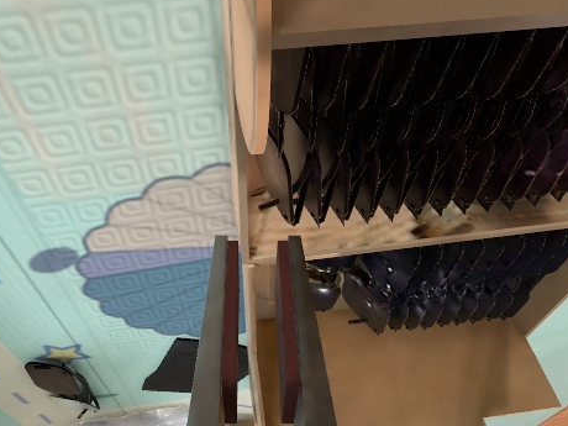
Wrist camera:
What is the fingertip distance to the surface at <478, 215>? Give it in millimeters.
about 175 mm

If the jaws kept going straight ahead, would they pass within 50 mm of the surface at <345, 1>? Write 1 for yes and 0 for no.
0

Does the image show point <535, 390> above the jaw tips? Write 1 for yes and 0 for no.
0

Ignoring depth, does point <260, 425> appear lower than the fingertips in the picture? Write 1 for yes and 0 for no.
1

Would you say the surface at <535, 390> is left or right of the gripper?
right

